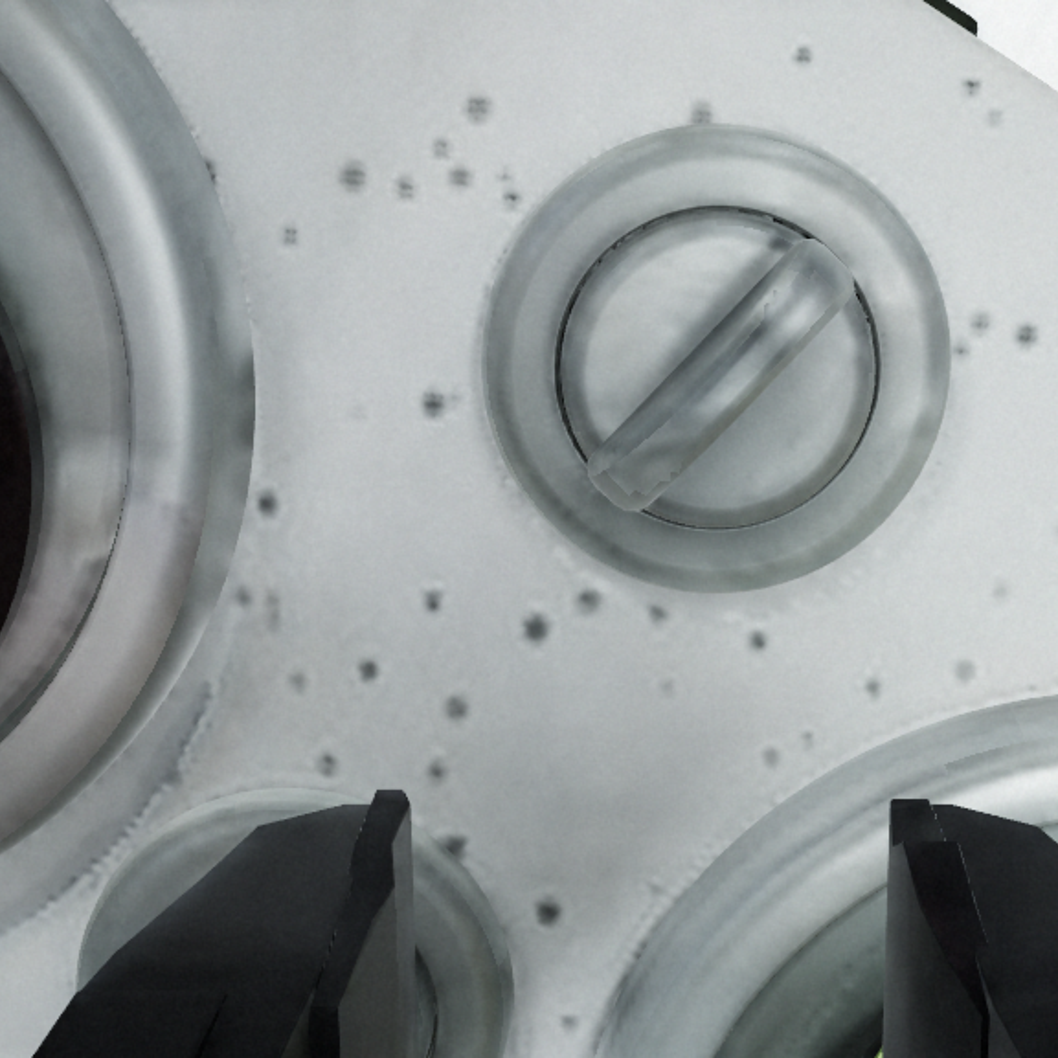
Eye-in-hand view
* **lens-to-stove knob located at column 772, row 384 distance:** 8 inches.
